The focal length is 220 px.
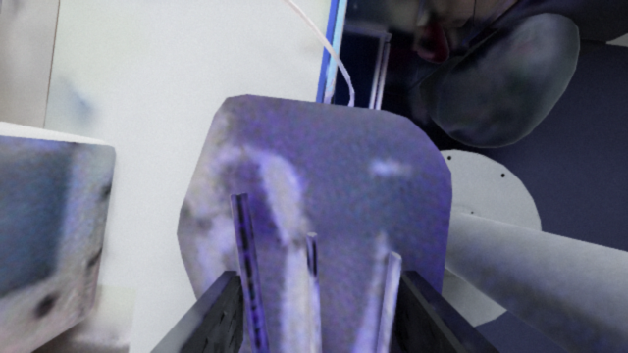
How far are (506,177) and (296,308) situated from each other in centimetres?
77.9

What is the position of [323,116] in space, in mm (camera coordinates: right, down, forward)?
(3, -20, 72)

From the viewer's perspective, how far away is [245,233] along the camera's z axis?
6.5cm

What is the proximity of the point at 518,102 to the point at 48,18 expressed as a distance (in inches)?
32.56

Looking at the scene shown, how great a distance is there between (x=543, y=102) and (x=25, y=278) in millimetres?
924

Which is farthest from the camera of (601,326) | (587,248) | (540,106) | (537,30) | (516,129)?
(516,129)

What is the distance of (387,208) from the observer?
72 millimetres

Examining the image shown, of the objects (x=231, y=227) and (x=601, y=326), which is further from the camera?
(x=601, y=326)

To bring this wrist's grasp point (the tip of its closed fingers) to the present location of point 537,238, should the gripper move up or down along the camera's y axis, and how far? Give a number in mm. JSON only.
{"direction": "down", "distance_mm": 61}

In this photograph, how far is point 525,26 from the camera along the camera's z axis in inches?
19.80

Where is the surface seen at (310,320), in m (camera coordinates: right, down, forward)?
(-0.001, 0.043, 0.065)

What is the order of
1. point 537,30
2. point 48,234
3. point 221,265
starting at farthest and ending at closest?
point 537,30, point 48,234, point 221,265

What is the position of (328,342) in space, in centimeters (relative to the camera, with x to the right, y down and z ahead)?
(0.5, 5.5, 7.1)

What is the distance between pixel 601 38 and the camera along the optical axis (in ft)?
1.85

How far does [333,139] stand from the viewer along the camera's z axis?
0.07 m

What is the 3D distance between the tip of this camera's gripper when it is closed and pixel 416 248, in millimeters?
37

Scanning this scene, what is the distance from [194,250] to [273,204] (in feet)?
0.10

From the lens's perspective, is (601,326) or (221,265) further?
(601,326)

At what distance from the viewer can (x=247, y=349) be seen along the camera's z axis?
7.1 cm

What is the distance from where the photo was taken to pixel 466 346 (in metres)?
0.04

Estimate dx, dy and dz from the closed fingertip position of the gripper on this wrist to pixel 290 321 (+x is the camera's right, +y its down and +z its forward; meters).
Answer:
(-0.010, 0.006, 0.001)

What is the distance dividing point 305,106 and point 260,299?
0.207 ft

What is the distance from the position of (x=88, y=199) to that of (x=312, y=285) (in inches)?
4.73

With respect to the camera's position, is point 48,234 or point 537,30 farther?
point 537,30

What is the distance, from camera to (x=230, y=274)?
0.07 metres

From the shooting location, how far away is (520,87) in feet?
1.79

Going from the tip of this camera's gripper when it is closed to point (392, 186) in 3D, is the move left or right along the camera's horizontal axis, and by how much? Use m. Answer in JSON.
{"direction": "right", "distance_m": 0.024}
